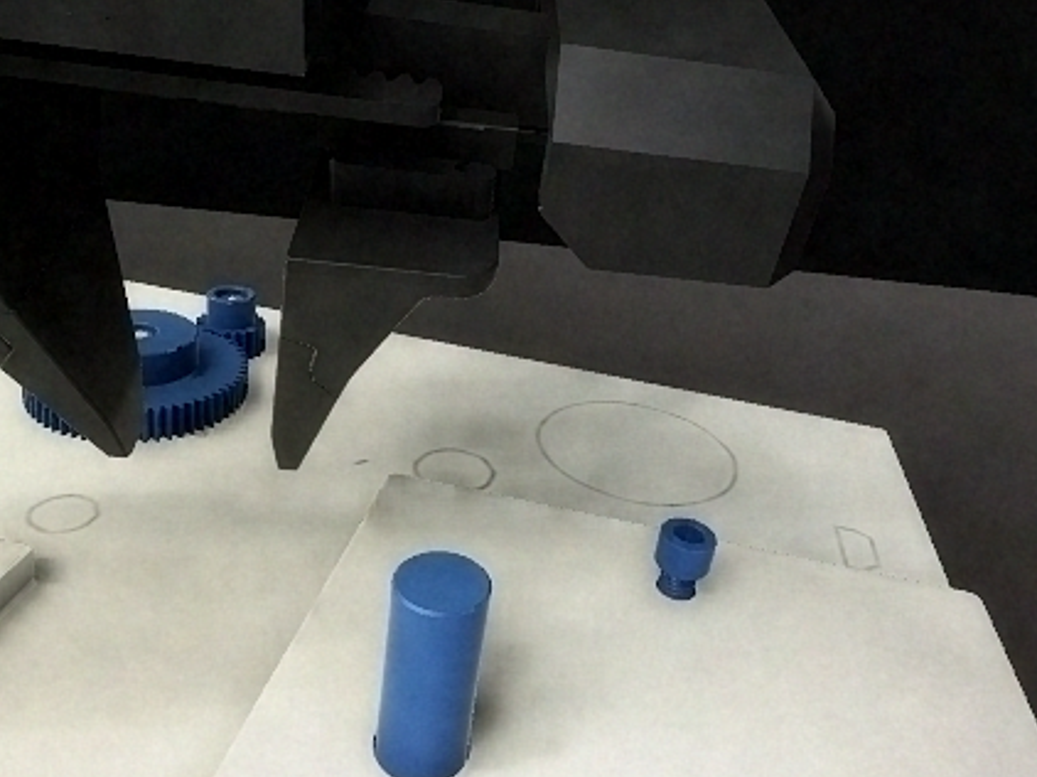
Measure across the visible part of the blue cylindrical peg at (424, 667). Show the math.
True size ≈ 1.5 cm
Edge pixels: (383, 663), (478, 673)
Apparent size = √((478 - 383)² + (673 - 663)²) = 96 px
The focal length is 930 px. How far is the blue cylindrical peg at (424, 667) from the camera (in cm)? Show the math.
Distance from the camera = focal length × true size / apparent size = 930 × 1.5 / 96 = 14.5 cm
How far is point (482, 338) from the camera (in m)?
0.374
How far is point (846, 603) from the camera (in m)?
0.216
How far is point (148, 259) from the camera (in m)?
0.398
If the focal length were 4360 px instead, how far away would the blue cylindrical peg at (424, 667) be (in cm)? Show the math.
Distance from the camera = focal length × true size / apparent size = 4360 × 1.5 / 96 = 68.1 cm
